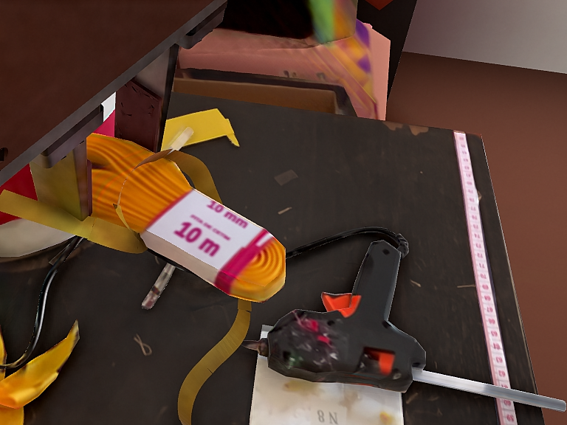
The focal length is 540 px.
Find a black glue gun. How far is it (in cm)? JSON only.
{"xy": [362, 341], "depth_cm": 34.7}
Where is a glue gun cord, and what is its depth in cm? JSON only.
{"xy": [44, 291], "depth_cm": 36.1}
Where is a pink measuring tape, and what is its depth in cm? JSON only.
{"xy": [492, 315], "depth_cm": 39.7}
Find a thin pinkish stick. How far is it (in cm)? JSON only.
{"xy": [153, 298], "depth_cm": 37.7}
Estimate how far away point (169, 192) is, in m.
0.23
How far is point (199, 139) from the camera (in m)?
0.49
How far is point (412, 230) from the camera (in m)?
0.44
